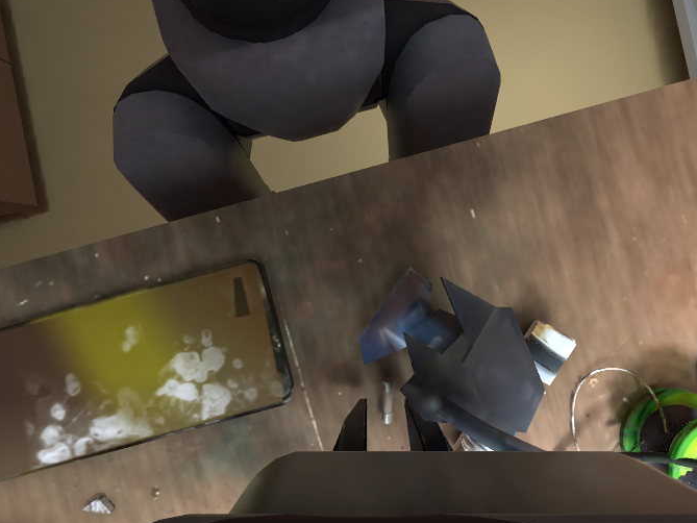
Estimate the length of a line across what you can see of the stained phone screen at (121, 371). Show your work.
Actual size ≈ 7.2 cm
Edges: (102, 299), (141, 443)
Size in pixels = √((141 - 102)² + (443 - 299)²) = 149 px
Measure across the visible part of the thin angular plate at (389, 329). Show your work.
Actual size ≈ 5.0 cm
Edges: (364, 365), (426, 280)
Size in pixels = √((426 - 364)² + (365 - 280)²) = 105 px
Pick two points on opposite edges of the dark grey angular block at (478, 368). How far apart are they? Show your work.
Actual size ≈ 4.7 cm
Edges: (403, 335), (542, 397)
Size in pixels = √((542 - 403)² + (397 - 335)²) = 152 px
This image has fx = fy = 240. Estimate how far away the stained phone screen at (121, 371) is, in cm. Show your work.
Depth = focal length × actual size / size in pixels = 240 × 7.2 / 149 = 11.6 cm
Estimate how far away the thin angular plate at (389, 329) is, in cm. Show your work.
Depth = focal length × actual size / size in pixels = 240 × 5.0 / 105 = 11.4 cm
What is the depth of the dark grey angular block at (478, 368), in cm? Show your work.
Depth = focal length × actual size / size in pixels = 240 × 4.7 / 152 = 7.4 cm
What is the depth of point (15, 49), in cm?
87.2
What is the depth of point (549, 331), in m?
0.10
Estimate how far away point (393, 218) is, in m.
0.12
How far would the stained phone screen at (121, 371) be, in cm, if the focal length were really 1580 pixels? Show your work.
Depth = focal length × actual size / size in pixels = 1580 × 7.2 / 149 = 76.3 cm
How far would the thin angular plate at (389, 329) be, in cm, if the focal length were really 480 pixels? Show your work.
Depth = focal length × actual size / size in pixels = 480 × 5.0 / 105 = 22.9 cm
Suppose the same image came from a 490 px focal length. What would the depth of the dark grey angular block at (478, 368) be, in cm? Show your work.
Depth = focal length × actual size / size in pixels = 490 × 4.7 / 152 = 15.2 cm
